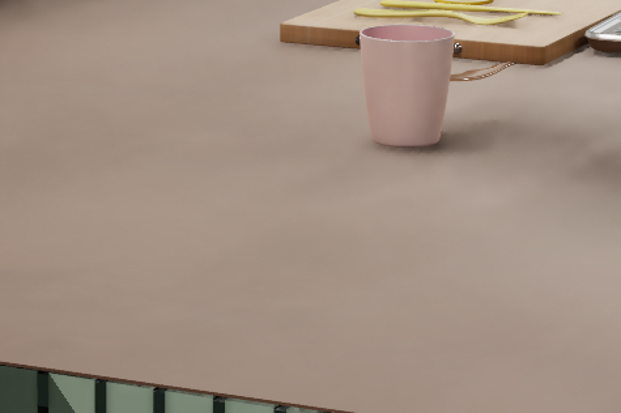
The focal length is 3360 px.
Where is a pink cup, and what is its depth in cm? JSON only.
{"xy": [399, 107], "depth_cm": 261.2}
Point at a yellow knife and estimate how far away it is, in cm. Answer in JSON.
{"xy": [456, 8], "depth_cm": 313.0}
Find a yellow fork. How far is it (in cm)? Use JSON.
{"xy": [381, 12], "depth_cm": 309.2}
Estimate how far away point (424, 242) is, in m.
2.325
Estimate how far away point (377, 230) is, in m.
2.357
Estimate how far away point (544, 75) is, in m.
2.930
